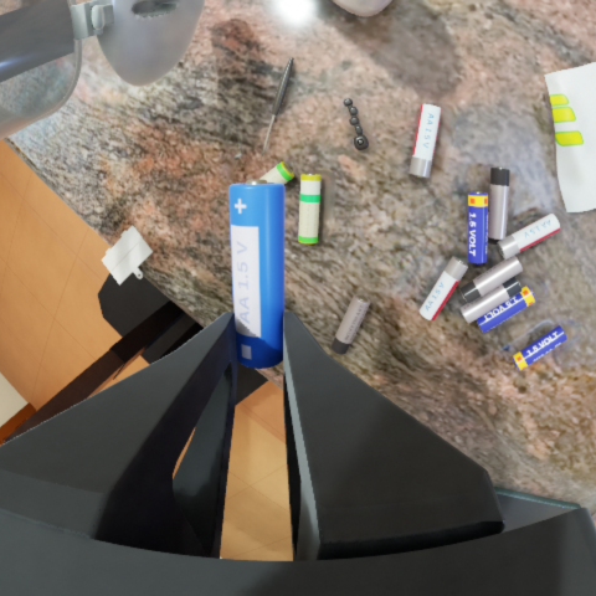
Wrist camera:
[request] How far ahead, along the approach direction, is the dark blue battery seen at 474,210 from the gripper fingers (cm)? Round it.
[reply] 13 centimetres
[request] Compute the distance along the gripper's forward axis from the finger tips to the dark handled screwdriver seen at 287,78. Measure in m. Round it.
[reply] 0.19 metres
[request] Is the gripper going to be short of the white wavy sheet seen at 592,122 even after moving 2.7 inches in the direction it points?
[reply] Yes
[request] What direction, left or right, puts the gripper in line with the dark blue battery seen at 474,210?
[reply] Right
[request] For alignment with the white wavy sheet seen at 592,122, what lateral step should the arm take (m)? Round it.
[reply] 0.23 metres right
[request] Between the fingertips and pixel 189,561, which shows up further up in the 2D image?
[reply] The fingertips
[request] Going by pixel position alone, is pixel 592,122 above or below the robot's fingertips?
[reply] Above
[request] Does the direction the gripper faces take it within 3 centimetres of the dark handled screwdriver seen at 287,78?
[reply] No
